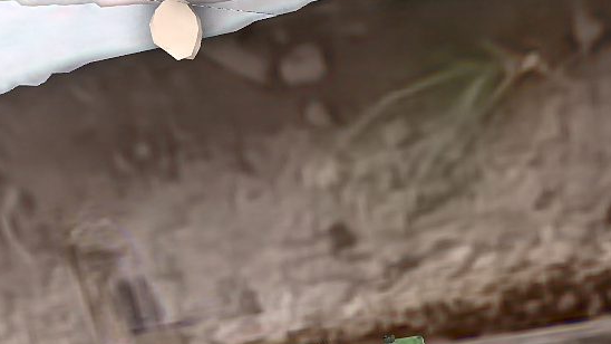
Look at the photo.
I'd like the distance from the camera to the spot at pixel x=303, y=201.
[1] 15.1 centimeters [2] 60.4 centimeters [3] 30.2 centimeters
[3]
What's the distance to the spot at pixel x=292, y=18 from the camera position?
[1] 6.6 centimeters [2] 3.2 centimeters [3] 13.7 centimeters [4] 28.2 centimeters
[4]
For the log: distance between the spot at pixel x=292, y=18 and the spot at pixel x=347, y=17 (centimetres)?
2.0 centimeters
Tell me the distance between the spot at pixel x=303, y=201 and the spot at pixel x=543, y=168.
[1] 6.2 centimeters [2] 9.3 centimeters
[2]
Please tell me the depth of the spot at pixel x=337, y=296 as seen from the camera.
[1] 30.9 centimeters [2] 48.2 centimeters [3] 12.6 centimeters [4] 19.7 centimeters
[1]
